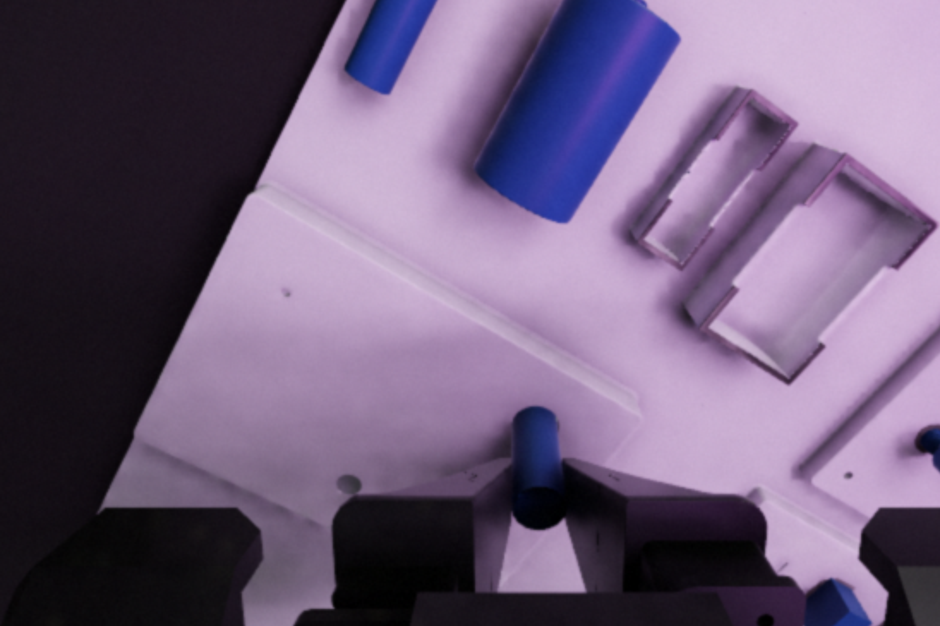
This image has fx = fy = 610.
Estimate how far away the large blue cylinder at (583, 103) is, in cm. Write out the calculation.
Real size ≈ 3.2 cm
Opposite edges: (524, 68), (626, 129)
Size in pixels = √((626 - 524)² + (129 - 68)²) = 119 px
Distance = focal length · real size / size in pixels = 610 · 3.2 / 119 = 16.4 cm
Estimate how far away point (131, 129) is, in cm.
19.8
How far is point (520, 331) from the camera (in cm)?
21.5
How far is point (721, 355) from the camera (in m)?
0.222
